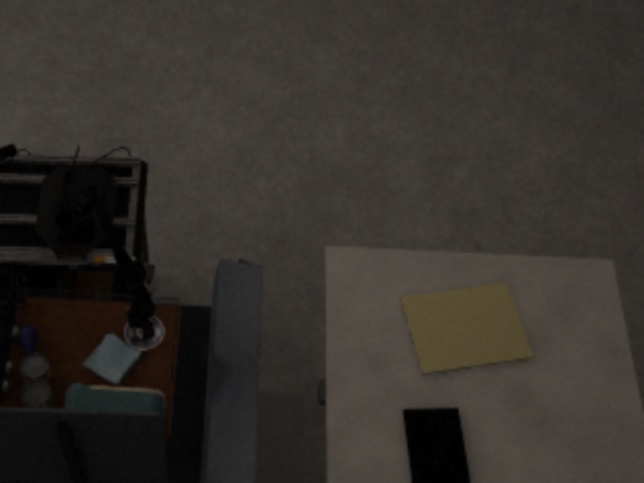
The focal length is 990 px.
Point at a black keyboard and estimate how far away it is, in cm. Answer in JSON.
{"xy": [443, 453], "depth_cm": 224.8}
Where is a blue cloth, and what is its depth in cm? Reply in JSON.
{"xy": [109, 355], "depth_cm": 239.9}
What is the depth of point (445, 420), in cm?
229.3
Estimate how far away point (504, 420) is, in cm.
232.0
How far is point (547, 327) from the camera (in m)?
2.47
